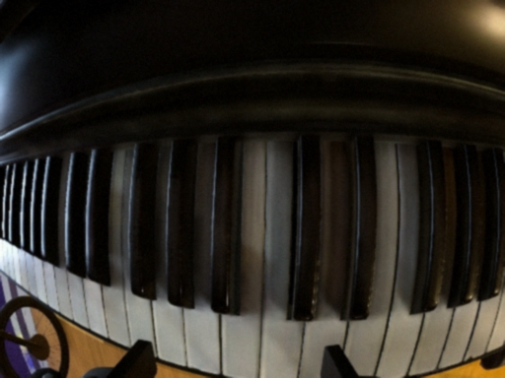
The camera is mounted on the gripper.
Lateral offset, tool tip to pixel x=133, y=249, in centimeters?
6.1 centimeters left

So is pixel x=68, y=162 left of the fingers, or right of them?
left

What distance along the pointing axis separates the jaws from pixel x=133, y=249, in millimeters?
approximately 12 millimeters

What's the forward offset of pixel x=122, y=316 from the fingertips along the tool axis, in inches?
approximately 1.1 inches

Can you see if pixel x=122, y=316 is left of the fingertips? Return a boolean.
true

